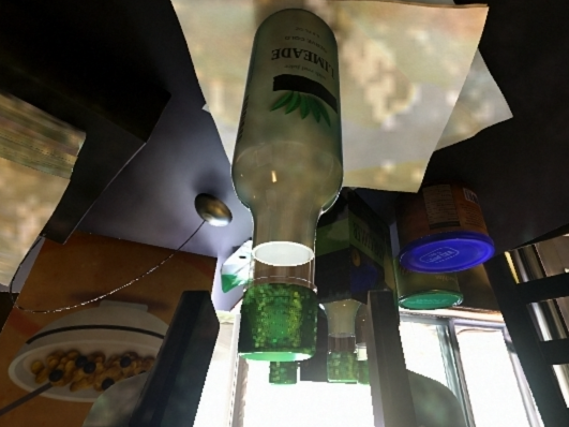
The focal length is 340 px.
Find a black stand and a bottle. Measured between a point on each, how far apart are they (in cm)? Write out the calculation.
Black stand: at (91, 98), depth ≈ 19.3 cm
Bottle: at (286, 79), depth ≈ 14.1 cm
Offset in the image plane ≈ 11.9 cm
Depth offset = 19.3 - 14.1 = 5.2 cm
Distance = √(offset in the image plane² + depth offset²) = √(11.9² + 5.2²) = 13.0 cm
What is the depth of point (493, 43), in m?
0.204
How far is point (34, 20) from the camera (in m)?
0.184
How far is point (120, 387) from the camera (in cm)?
8.3
